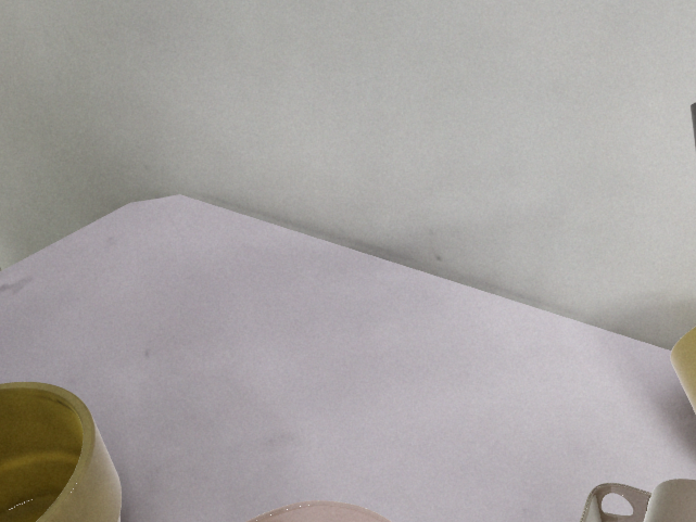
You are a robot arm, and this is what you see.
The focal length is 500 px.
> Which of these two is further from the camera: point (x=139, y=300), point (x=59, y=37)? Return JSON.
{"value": "point (x=59, y=37)"}
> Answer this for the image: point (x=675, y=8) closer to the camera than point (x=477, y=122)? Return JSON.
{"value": true}
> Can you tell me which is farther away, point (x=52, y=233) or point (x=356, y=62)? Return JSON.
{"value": "point (x=52, y=233)"}
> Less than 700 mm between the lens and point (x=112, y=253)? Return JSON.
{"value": true}
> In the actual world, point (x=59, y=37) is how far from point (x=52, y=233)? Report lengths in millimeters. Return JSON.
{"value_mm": 290}
